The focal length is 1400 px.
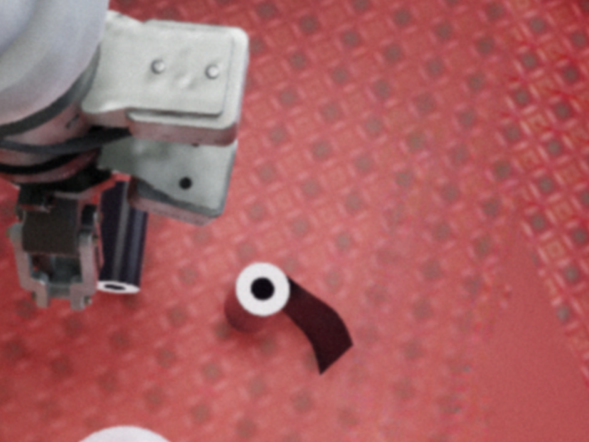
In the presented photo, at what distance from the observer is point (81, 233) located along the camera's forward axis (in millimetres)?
634

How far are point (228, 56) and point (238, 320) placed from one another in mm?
286

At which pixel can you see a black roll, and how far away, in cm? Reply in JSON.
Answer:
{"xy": [266, 283], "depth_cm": 76.3}

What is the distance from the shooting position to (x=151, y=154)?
606 mm

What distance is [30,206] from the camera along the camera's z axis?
0.60 metres

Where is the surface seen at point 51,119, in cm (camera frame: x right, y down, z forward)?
(-8.8, -3.6, 50.4)

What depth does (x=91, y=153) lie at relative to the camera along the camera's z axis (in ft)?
1.85

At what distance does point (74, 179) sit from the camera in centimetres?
60.1

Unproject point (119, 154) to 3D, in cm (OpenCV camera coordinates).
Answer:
(-7.5, -2.8, 60.1)

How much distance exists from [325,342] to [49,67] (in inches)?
14.81

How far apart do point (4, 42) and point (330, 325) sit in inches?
14.82

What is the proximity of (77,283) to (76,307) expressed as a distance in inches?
0.61

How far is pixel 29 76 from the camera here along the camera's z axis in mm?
437

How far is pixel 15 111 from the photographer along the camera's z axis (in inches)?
17.79

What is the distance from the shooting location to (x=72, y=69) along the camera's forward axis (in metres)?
0.46
